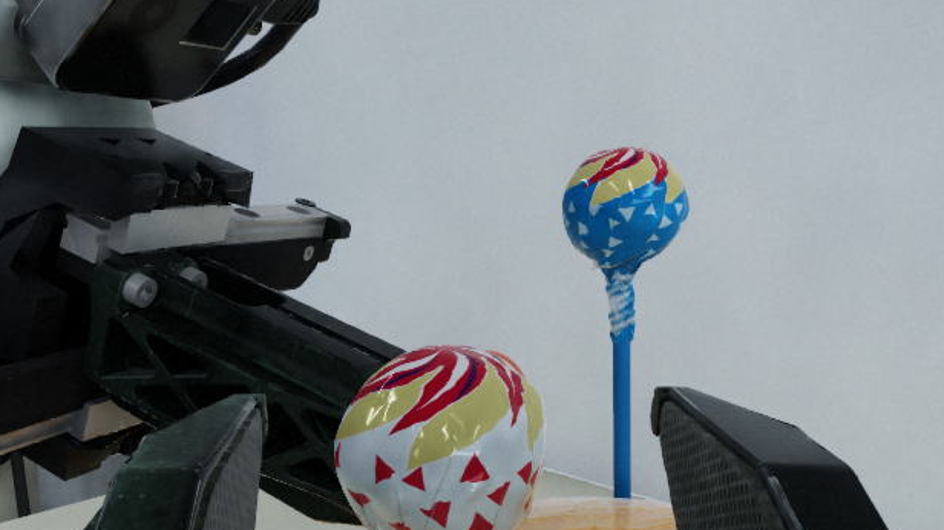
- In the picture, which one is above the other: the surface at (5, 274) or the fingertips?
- the surface at (5, 274)
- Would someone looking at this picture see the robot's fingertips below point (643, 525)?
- no
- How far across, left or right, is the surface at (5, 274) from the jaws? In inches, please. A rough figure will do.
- 3 inches left
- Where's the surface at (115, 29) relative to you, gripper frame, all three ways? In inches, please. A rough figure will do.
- 2 inches left, then 1 inch up, then 3 inches forward
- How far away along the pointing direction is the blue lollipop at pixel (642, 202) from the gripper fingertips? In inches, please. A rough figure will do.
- 3 inches
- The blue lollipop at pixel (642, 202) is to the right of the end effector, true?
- yes
